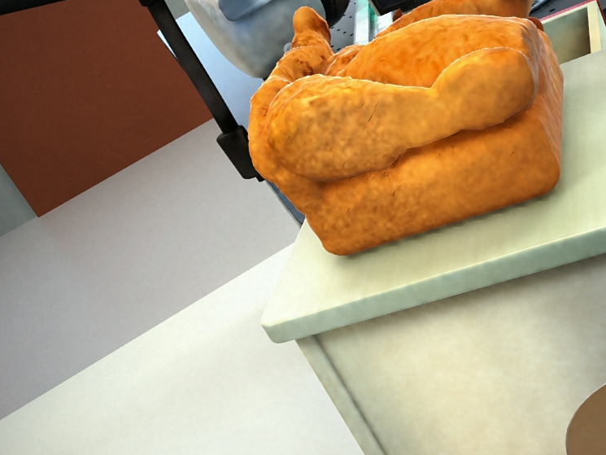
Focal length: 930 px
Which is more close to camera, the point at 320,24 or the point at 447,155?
point at 447,155

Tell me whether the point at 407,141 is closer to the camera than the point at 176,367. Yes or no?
yes

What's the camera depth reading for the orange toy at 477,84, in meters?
0.297

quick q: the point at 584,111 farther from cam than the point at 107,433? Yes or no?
no

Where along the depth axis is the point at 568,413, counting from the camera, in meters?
0.341

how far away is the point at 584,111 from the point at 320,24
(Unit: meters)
0.118

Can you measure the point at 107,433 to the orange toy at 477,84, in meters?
1.988

